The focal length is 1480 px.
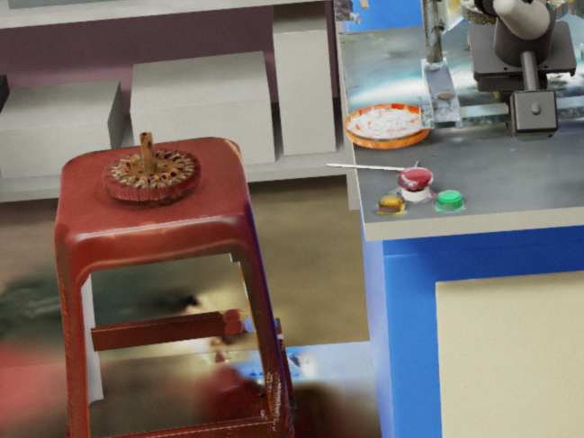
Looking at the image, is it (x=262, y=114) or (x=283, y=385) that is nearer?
(x=283, y=385)

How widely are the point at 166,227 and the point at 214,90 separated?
1.173 metres

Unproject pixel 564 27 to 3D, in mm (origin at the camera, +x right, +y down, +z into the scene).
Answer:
(277, -195, 1506)

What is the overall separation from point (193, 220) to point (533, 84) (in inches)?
35.92

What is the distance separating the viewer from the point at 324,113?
337.5cm

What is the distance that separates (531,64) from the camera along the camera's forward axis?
1449 millimetres

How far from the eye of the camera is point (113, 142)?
11.307 feet

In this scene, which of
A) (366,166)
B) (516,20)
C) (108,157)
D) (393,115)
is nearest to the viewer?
(516,20)

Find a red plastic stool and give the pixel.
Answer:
(107, 233)

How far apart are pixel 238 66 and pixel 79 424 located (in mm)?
1351

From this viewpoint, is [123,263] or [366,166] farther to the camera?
[123,263]

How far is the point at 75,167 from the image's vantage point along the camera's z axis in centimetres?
247.0

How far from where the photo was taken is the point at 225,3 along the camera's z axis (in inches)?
125.17

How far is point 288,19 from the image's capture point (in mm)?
3363

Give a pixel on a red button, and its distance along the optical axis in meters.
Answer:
[416, 178], 1.592 meters

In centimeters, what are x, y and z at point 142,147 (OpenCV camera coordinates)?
(-23.5, -11.2, 231.9)

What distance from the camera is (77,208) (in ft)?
7.655

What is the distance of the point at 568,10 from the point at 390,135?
0.264 meters

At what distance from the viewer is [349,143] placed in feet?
10.894
